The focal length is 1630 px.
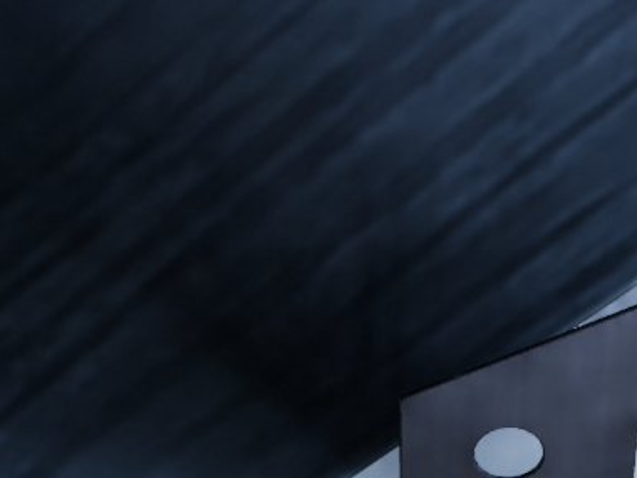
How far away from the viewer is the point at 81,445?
0.478 feet

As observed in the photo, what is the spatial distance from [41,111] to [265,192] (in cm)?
1.8

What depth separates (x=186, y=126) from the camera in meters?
0.13

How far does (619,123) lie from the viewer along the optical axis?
0.410 feet

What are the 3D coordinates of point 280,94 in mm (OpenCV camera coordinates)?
(-3, -11, 125)

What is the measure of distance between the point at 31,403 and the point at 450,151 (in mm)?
44

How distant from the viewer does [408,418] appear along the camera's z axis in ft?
0.40

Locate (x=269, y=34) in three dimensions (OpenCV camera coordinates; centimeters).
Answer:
(-0.4, -1.5, 12.2)

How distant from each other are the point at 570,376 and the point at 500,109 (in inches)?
0.84

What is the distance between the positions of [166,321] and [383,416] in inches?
0.82

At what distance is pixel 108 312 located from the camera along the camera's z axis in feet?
0.45

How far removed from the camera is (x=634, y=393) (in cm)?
11.9

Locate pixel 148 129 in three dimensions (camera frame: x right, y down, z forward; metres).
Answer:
(-0.013, -0.008, 0.127)

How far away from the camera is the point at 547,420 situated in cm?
12.1

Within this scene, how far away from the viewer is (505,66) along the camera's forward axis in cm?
12.2

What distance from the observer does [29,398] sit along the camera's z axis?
0.469ft
